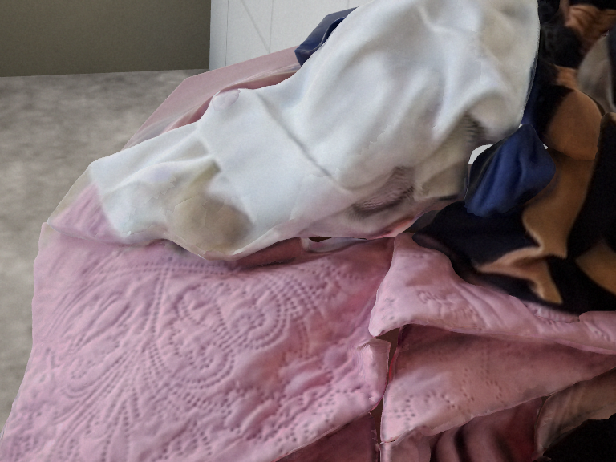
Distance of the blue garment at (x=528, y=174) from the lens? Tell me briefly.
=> It's about 43.1 cm away.
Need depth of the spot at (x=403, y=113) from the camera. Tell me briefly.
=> I'd estimate 44.7 cm.
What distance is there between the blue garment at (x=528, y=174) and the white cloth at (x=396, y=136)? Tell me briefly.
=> Roughly 6.8 cm.
